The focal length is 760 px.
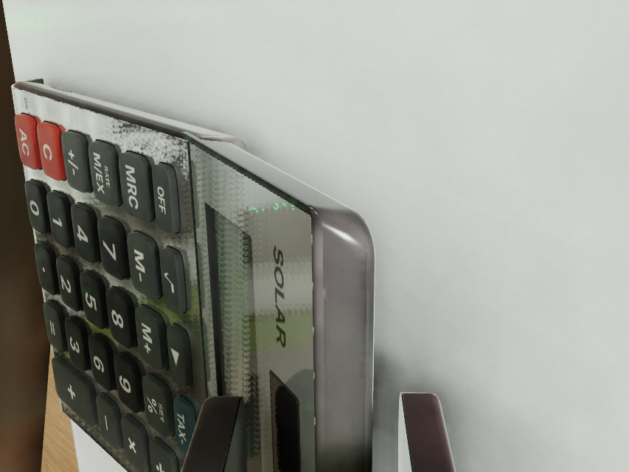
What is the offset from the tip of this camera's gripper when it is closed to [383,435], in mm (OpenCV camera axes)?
(13, 4, 17)

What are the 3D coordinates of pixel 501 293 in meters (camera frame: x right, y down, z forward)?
(0.030, 0.009, 0.123)

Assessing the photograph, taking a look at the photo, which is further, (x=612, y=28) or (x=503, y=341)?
(x=503, y=341)

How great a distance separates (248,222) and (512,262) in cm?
4.3

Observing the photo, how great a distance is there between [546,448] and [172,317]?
0.083 meters

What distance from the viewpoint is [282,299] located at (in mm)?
118

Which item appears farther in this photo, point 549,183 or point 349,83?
point 349,83

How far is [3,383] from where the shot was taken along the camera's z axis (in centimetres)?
41.1

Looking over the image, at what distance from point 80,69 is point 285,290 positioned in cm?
11.7

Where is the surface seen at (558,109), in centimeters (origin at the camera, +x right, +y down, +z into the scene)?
(3.5, -1.8, 10.7)

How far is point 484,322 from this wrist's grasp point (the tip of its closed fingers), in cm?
3.6

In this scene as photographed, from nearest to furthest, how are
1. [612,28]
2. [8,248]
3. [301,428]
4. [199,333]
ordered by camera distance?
[612,28] → [301,428] → [199,333] → [8,248]

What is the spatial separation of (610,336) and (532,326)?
0.043ft

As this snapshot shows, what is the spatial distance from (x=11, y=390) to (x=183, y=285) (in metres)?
0.302

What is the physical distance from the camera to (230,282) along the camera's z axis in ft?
0.465

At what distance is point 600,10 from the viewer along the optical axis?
3.91 inches

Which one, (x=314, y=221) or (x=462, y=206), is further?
(x=462, y=206)

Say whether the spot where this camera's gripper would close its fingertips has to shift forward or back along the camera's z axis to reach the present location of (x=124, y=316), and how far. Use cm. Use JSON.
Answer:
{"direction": "forward", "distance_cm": 4.6}

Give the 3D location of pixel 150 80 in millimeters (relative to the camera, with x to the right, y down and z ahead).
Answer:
(-39, -37, 181)

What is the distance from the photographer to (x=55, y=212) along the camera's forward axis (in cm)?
19.8

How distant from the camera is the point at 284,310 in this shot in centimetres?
11.8

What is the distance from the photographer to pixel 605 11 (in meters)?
0.099

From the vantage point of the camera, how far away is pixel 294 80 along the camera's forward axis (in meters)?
0.145

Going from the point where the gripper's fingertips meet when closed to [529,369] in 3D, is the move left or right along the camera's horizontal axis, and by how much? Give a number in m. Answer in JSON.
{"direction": "right", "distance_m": 0.034}

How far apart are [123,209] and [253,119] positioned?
0.038 m

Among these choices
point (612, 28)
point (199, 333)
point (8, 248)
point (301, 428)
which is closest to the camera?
point (612, 28)

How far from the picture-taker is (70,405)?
0.742 feet
